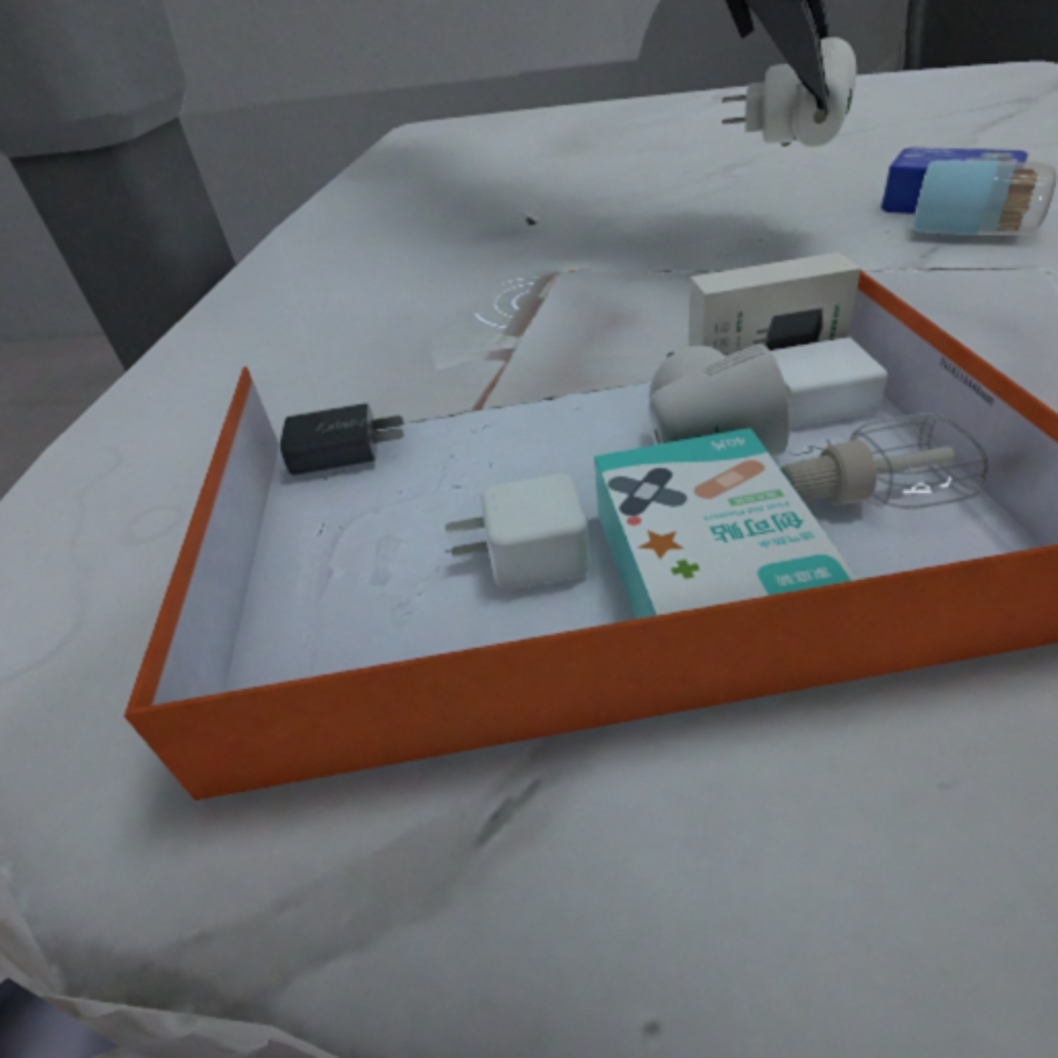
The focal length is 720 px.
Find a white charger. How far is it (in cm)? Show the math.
Pixel: (531, 522)
Opposite edges: (508, 482), (527, 585)
Size in the image = sqrt((527 - 508)**2 + (585 - 482)**2) = 105 px
True size ~ 4.3 cm
Distance from the camera = focal length * true size / size in the image = 720 * 4.3 / 105 = 29.5 cm
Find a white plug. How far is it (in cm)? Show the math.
Pixel: (805, 124)
Opposite edges: (777, 66), (818, 146)
Size in the image = sqrt((818 - 777)**2 + (146 - 66)**2) = 90 px
True size ~ 5.4 cm
Distance from the camera = focal length * true size / size in the image = 720 * 5.4 / 90 = 43.2 cm
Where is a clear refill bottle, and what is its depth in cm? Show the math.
Pixel: (935, 471)
Opposite edges: (876, 468), (983, 449)
Size in the image = sqrt((983 - 876)**2 + (468 - 449)**2) = 109 px
True size ~ 4.1 cm
Distance from the camera = focal length * true size / size in the image = 720 * 4.1 / 109 = 27.1 cm
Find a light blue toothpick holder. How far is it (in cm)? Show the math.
Pixel: (951, 196)
Opposite edges: (922, 188), (987, 202)
Size in the image = sqrt((987 - 922)**2 + (202 - 188)**2) = 66 px
True size ~ 4.2 cm
Distance from the camera = focal length * true size / size in the image = 720 * 4.2 / 66 = 45.8 cm
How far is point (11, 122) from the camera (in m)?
0.501
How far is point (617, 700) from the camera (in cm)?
23.0
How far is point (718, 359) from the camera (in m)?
0.322
